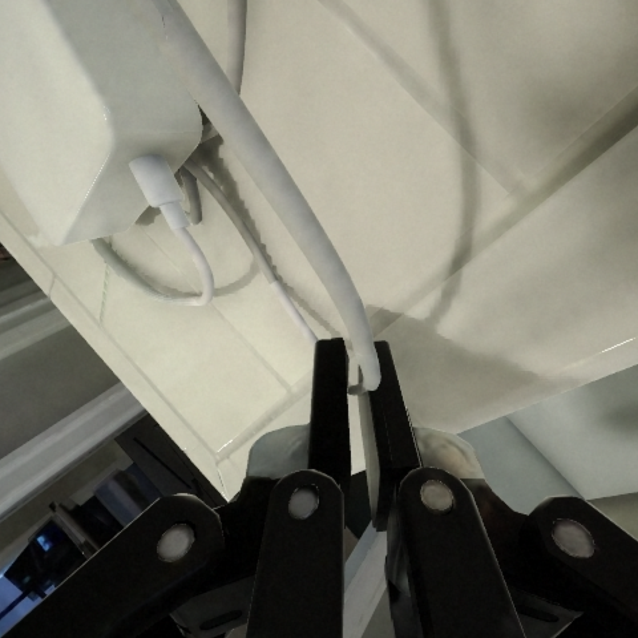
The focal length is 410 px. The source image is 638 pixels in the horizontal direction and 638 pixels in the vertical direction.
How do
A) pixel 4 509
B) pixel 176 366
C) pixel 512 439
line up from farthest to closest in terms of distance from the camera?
pixel 4 509
pixel 512 439
pixel 176 366

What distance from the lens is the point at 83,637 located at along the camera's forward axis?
0.161ft

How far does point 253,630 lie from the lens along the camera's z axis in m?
0.049

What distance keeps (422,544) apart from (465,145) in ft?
0.237

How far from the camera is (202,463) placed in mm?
260

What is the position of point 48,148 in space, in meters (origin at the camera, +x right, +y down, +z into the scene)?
(-0.074, -0.047, 0.112)

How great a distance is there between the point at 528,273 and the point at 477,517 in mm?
51

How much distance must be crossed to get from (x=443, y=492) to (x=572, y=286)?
0.049 m

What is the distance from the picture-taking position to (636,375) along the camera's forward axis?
0.834 feet

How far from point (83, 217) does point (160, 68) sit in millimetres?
51

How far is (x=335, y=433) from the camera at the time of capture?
77 millimetres

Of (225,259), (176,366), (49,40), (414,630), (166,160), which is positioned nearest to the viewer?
(414,630)

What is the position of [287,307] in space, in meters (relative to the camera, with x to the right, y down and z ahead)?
(-0.010, -0.004, 0.128)

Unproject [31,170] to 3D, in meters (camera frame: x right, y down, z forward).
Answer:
(-0.089, -0.046, 0.126)

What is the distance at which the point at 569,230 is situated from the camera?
0.077m

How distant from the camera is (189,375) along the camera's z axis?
212mm

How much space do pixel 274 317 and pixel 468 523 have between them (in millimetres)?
98

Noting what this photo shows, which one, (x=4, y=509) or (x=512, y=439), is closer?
(x=512, y=439)

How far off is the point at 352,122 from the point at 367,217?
22mm

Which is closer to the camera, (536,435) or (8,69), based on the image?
(8,69)

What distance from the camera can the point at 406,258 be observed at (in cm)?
10.2

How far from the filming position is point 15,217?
247mm
